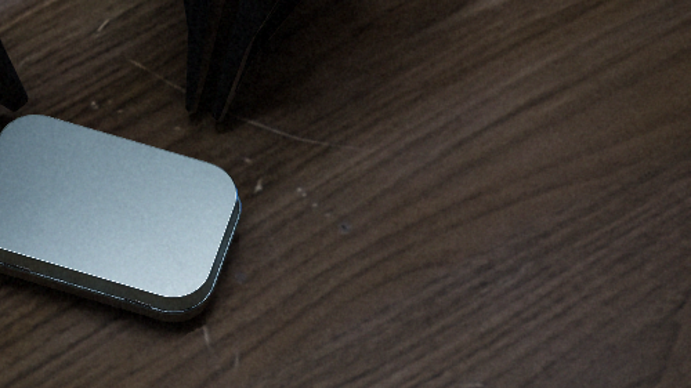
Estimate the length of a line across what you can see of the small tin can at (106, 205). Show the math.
True span ≈ 6.3 cm
Endpoints: (79, 296), (126, 139)
Span in pixels = √((126 - 79)² + (296 - 139)²) = 164 px
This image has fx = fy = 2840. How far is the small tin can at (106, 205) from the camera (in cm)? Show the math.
Distance = focal length × true span / span in pixels = 2840 × 6.3 / 164 = 109.1 cm
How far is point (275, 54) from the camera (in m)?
1.125
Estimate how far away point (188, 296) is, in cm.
105.3
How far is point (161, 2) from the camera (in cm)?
113.5
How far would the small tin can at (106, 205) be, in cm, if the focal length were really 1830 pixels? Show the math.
Distance = focal length × true span / span in pixels = 1830 × 6.3 / 164 = 70.3 cm
